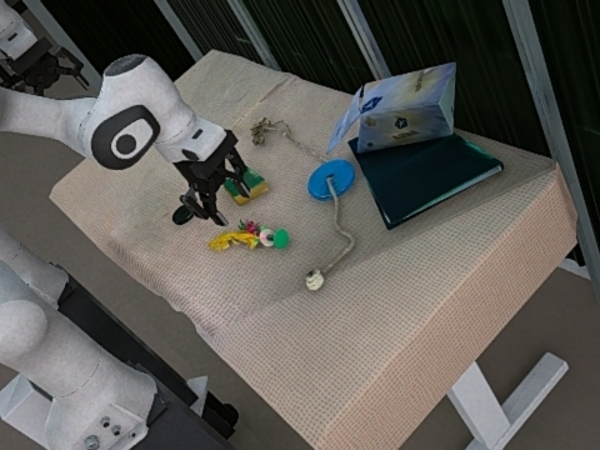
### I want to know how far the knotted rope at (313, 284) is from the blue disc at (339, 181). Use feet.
0.8

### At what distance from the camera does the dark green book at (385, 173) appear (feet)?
4.6

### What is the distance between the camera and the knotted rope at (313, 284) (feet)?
4.2

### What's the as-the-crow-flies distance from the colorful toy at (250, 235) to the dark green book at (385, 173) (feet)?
1.0

